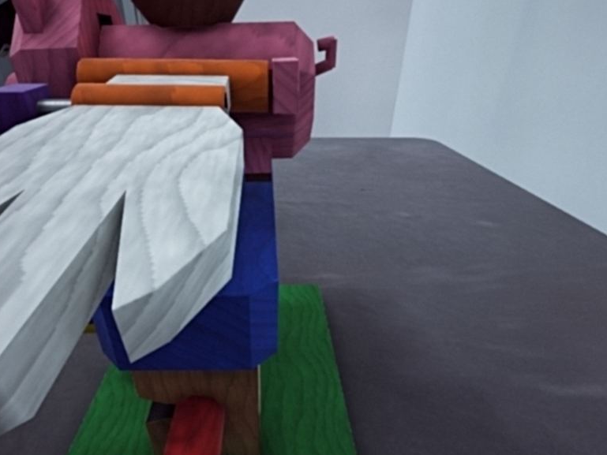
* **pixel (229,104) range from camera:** 11.2 cm
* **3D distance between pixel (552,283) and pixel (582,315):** 4.5 cm
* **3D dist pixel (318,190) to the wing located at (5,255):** 50.1 cm
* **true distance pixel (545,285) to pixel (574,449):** 16.9 cm
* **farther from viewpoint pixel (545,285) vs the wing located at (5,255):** pixel (545,285)
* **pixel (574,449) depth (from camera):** 18.9 cm
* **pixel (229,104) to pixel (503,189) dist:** 53.9 cm
